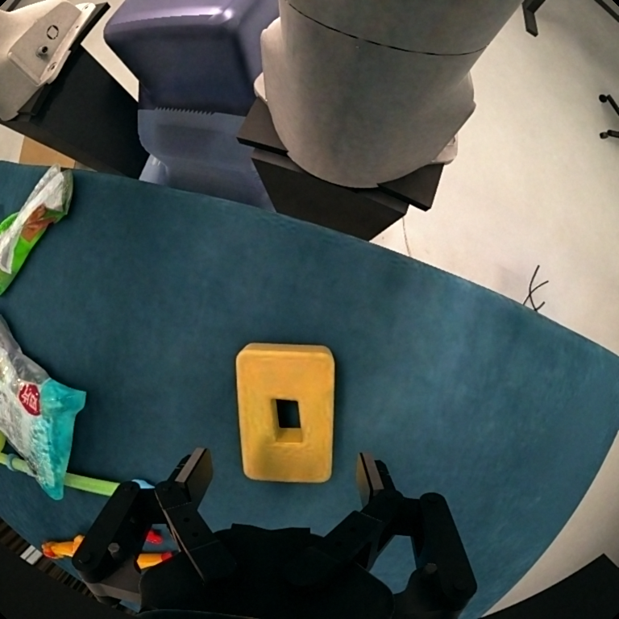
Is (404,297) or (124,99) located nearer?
(404,297)

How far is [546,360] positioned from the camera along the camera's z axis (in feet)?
0.79

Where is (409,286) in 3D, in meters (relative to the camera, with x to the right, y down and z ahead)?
(0.082, -0.019, 0.234)

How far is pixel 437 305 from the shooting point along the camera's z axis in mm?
235

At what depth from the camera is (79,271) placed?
0.765ft

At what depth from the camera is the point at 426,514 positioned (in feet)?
0.31

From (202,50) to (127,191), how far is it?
18.8 cm

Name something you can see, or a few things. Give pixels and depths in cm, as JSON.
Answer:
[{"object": "yellow block", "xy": [307, 450], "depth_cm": 21.5}]

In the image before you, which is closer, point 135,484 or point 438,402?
point 135,484

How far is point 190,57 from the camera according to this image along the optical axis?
0.24 meters

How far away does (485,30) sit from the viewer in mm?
64

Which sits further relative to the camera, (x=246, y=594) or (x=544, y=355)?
(x=544, y=355)

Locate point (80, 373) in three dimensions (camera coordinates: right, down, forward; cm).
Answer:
(-23.8, 6.7, 24.2)

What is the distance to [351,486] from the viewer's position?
24.9 centimetres

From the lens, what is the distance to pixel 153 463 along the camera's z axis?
0.25 m

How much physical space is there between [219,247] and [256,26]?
0.890 ft

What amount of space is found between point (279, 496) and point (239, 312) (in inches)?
7.16

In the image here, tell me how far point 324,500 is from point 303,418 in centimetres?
11.4
